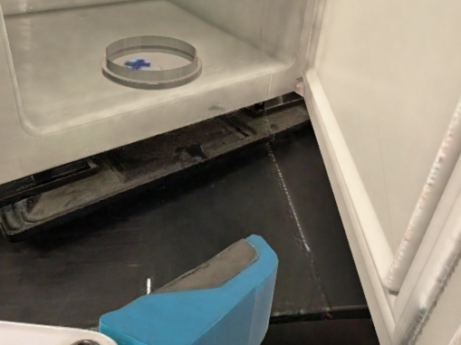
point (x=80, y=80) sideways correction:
0.102 metres left
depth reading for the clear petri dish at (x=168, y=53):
0.450 metres
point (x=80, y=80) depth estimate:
0.382 metres
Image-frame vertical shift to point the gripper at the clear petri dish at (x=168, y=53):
up
